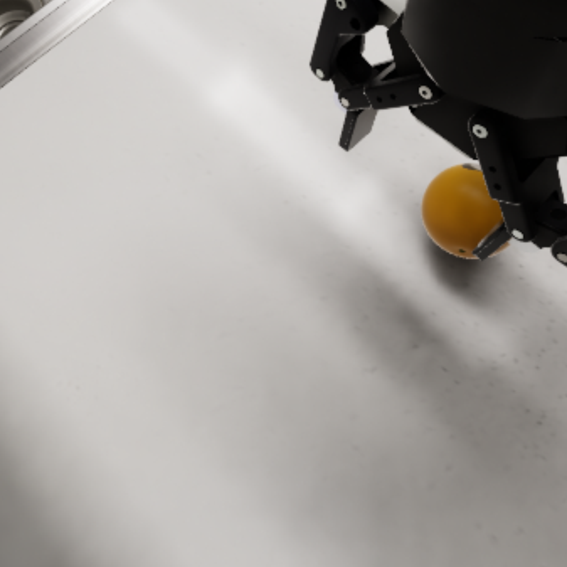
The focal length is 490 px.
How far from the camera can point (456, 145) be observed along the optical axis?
208 mm

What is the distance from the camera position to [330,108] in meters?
0.372

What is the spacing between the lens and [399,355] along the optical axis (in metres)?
0.336

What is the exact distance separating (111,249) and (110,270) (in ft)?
0.050

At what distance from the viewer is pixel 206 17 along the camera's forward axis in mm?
394

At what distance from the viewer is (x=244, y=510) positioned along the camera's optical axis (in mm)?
321

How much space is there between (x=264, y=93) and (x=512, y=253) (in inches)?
8.48

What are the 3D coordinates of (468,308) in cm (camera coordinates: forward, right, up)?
(34.0, 11.9, -1.1)

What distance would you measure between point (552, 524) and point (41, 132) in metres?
0.436

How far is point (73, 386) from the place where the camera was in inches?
13.29

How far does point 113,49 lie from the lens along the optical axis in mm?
390

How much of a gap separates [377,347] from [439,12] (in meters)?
0.233

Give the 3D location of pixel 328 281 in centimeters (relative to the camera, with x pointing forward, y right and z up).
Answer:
(34.6, 3.0, 0.6)

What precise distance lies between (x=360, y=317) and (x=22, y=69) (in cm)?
34.9

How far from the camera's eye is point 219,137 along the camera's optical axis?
37.0cm

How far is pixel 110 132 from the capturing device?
1.228 ft

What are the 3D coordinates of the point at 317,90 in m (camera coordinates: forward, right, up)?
(0.376, 0.026, 0.158)
